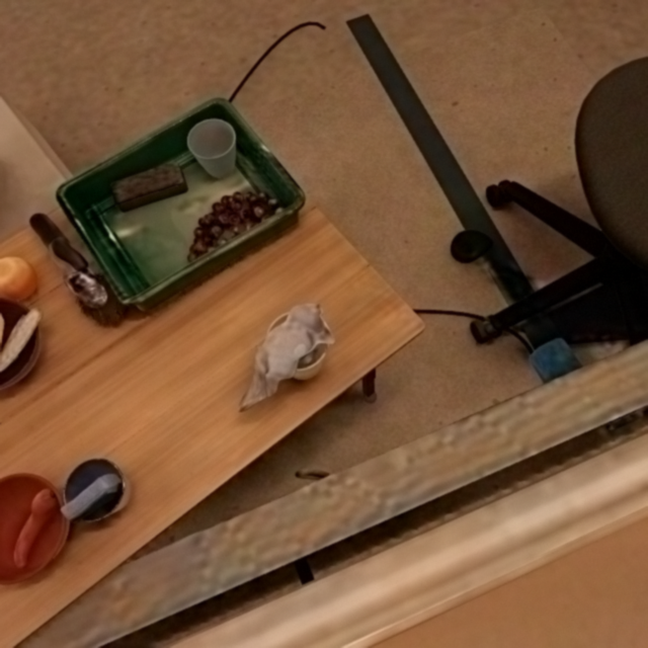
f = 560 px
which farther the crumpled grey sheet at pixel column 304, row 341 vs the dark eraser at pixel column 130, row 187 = the dark eraser
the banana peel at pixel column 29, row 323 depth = 88.0 cm
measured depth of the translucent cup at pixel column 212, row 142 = 102.2 cm
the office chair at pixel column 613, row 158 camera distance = 94.2 cm
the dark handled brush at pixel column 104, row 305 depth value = 92.7 cm
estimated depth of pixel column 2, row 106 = 135.9 cm
